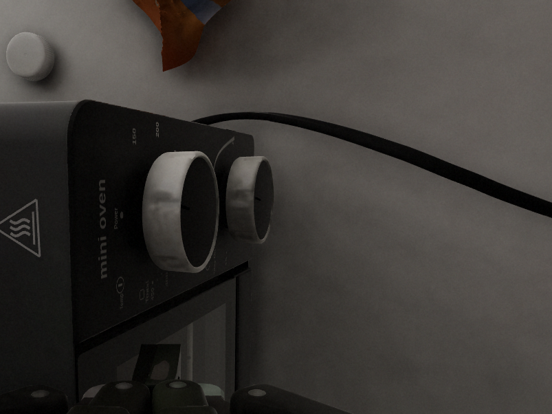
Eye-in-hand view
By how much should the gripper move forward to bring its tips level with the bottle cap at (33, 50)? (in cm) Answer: Roughly 19.9 cm.
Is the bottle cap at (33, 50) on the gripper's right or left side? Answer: Left.
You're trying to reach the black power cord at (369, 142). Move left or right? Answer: Right.
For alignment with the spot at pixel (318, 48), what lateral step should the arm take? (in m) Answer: Right: 0.080 m.
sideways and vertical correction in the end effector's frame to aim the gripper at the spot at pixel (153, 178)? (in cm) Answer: Left: 0.3 cm / up: 6.1 cm.
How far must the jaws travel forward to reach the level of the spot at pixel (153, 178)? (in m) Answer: Roughly 0.015 m.
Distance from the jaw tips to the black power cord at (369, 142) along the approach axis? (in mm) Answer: Roughly 116 mm.
